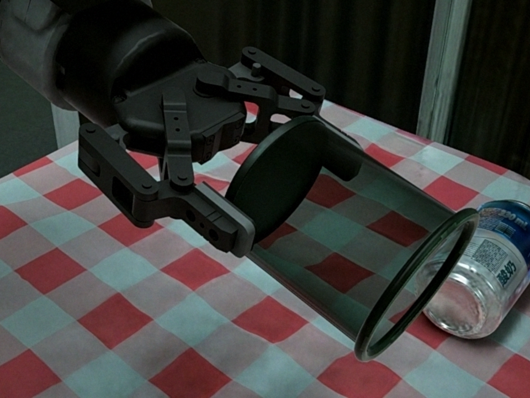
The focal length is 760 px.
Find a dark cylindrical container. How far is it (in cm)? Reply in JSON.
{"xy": [320, 226], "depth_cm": 35.0}
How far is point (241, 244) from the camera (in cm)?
36.7
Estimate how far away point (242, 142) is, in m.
0.767
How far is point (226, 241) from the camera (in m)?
0.365
